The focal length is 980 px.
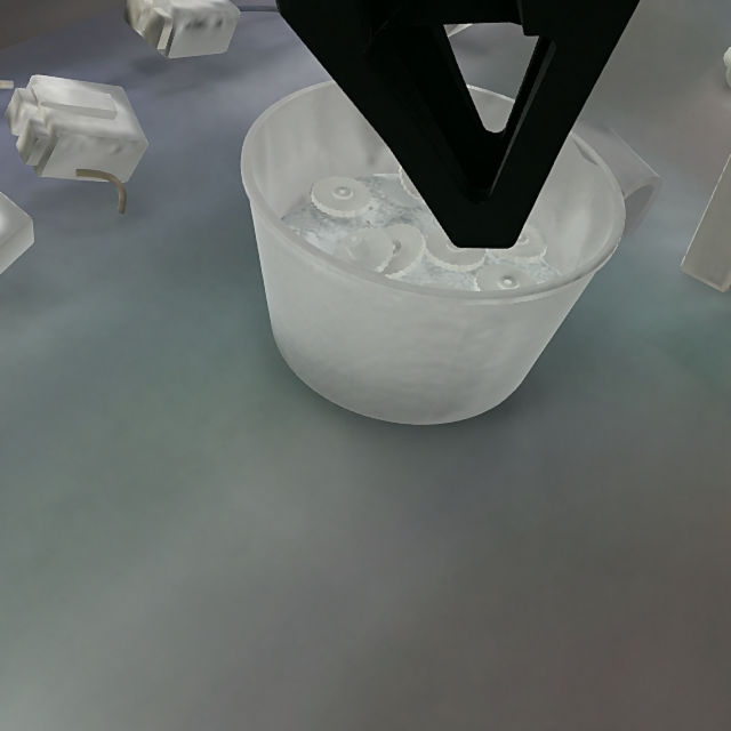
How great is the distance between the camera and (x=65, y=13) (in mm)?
366

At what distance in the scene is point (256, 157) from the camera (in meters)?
0.24

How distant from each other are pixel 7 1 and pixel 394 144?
0.20m

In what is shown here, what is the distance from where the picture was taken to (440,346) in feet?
0.72

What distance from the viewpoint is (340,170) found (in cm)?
27.6

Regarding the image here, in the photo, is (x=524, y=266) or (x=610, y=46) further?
(x=524, y=266)

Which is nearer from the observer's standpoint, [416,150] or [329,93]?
[416,150]

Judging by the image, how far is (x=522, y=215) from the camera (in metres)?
0.22

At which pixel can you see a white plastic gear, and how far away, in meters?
(404, 257), 0.241 meters

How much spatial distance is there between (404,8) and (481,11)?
15mm

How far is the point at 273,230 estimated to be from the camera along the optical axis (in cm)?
21.4

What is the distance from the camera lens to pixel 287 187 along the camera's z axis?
0.859 ft

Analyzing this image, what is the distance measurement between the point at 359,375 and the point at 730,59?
0.26 metres

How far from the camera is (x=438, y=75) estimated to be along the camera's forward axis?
9.13 inches

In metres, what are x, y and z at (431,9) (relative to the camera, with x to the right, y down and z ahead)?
(0.012, -0.067, 0.185)

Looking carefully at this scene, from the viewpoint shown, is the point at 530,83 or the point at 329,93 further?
the point at 329,93

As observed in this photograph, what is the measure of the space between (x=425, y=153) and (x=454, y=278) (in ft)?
0.15

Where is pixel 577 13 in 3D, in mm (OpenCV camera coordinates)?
(37, -62, 172)
